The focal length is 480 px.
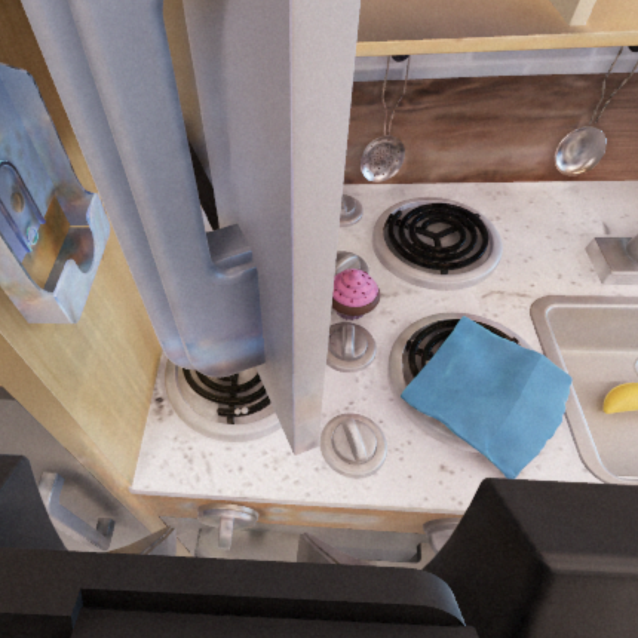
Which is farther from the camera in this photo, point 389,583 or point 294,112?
point 294,112

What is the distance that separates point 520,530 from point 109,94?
0.242ft

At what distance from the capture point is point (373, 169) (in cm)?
56.8

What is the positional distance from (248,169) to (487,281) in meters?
0.470

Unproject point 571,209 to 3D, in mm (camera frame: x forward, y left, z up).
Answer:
(591, -277, 126)

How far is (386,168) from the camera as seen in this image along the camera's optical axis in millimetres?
573

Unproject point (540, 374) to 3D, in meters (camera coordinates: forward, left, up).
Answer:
(0.428, -0.175, -0.044)

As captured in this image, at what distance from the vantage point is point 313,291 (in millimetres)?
91

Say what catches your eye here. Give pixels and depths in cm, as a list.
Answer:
- silver utensil [367,165]: 56.1 cm
- stove knob [347,436]: 40.0 cm
- blue cloth [521,396]: 41.1 cm

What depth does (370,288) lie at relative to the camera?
0.455 meters

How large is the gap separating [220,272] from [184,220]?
20 mm

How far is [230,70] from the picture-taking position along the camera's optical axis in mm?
77

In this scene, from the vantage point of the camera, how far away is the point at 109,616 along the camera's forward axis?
3.3cm

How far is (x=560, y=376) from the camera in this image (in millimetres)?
433

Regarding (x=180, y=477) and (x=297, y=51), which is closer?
(x=297, y=51)

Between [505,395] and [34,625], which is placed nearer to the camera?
[34,625]

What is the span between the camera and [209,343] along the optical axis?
0.125 meters

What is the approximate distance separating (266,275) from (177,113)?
1.60 inches
